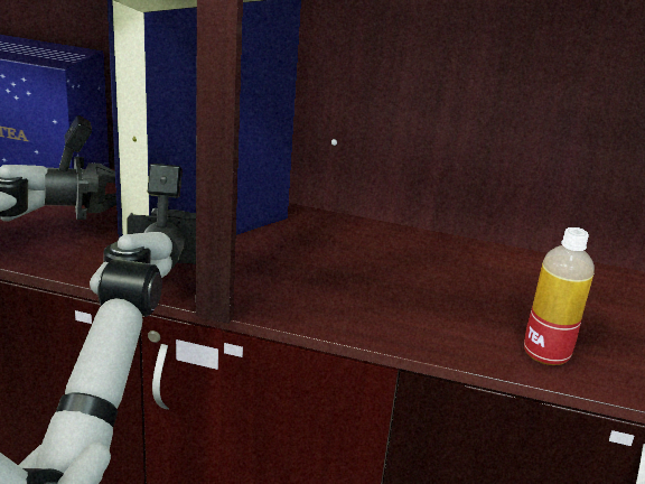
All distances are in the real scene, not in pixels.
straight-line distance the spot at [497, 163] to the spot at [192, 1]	2 ft
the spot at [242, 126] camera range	4 ft
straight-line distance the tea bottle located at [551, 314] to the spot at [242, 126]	2 ft
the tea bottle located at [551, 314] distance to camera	3 ft
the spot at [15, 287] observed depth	4 ft
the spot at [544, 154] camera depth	4 ft
